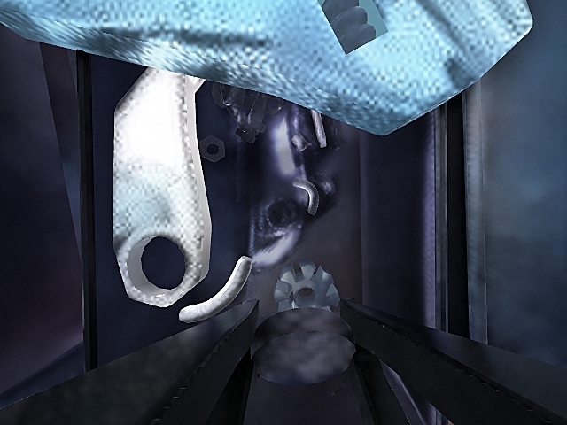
Where along the depth axis is point (279, 406), counting from the camera in millimetres? -> 62 millimetres
I'd like the distance from the camera to the silver toothed disc at pixel (319, 297). Give it in millimetres. -> 88 millimetres
Work out how far the silver toothed disc at pixel (319, 297) is from point (317, 218). Give it in millimetres. -> 40 millimetres
Pick the farther one: point (276, 285) or point (462, 402). -> point (276, 285)
